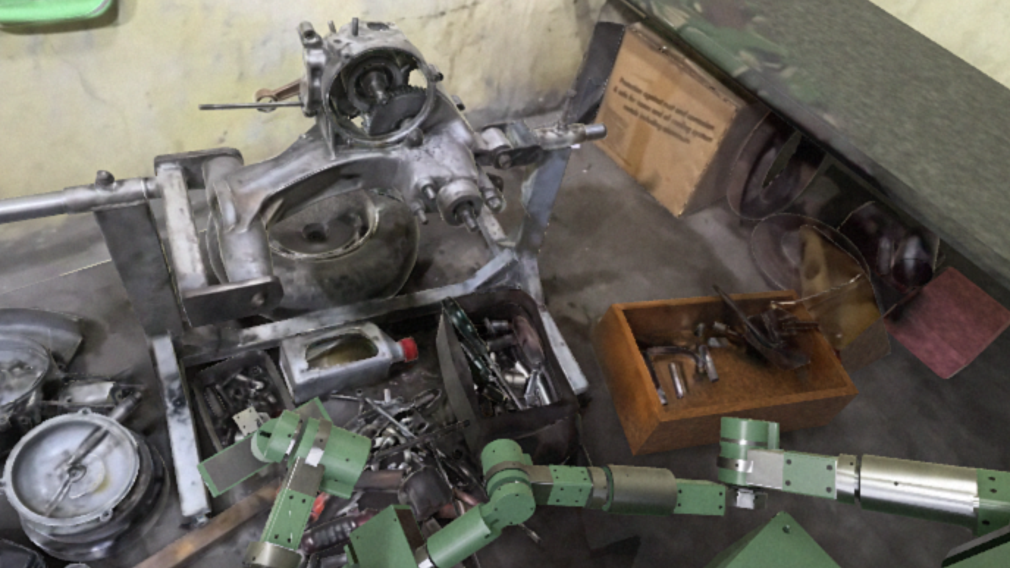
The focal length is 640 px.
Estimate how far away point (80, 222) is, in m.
1.155
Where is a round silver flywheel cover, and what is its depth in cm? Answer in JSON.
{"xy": [47, 465], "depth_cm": 85.1}
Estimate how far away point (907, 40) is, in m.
1.443
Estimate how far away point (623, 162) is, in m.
1.664
